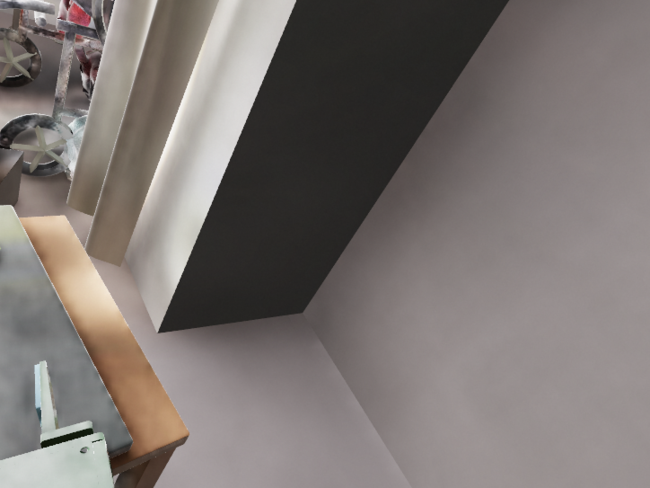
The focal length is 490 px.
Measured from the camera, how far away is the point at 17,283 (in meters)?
0.587

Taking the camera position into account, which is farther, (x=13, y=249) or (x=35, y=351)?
(x=13, y=249)

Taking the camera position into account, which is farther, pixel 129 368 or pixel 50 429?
pixel 129 368

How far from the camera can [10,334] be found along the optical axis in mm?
534

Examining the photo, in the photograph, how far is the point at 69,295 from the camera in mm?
633

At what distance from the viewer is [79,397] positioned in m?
0.516

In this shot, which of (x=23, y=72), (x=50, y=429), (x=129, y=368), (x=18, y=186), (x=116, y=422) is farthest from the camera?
(x=23, y=72)

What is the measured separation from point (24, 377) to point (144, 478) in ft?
0.646

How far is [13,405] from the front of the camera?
1.569ft

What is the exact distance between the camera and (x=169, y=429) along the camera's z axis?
0.557 meters

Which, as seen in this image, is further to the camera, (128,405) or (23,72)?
(23,72)

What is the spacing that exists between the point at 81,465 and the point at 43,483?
0.057 feet

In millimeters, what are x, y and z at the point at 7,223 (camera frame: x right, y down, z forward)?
(-425, -25, 649)

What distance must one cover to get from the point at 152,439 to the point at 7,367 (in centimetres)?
16.9

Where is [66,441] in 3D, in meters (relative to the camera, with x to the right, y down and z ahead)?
(-0.141, 0.107, 0.255)

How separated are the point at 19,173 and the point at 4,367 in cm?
81.6

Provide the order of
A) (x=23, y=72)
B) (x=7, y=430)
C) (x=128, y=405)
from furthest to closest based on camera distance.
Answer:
(x=23, y=72) > (x=128, y=405) > (x=7, y=430)

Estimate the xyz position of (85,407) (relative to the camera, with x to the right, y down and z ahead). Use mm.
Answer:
(-260, 176, 511)

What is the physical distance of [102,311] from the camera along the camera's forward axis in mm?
638

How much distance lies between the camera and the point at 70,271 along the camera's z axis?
2.172 feet

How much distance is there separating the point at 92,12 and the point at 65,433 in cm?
111.6

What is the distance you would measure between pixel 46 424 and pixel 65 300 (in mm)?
389

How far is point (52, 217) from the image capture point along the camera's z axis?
28.37 inches
